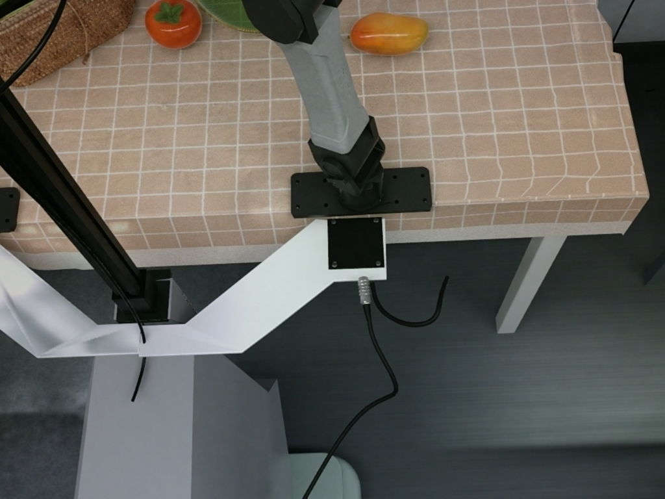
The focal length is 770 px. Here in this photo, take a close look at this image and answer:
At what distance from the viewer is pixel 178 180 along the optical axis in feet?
3.682

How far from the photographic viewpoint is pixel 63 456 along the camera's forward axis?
5.605 ft

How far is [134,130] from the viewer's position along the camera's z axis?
116.2 cm

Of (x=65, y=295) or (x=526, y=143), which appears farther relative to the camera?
(x=65, y=295)

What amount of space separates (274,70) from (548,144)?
43.2 cm

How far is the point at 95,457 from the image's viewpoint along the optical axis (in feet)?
3.282

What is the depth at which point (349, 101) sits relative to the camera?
0.905 metres

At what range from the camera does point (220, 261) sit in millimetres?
1195

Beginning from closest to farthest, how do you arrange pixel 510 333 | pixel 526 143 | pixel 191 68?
pixel 526 143 < pixel 191 68 < pixel 510 333

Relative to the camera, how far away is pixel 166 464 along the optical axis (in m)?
0.991

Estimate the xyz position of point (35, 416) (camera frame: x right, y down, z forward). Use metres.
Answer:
(-0.677, 0.381, 1.748)

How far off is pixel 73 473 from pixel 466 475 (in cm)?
86.2

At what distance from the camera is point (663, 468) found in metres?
1.643

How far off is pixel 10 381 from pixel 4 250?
0.806 m

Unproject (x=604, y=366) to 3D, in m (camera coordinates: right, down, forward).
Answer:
(0.616, 0.266, 1.740)

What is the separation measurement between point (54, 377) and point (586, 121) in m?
1.305

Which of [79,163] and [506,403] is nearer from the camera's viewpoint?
[79,163]
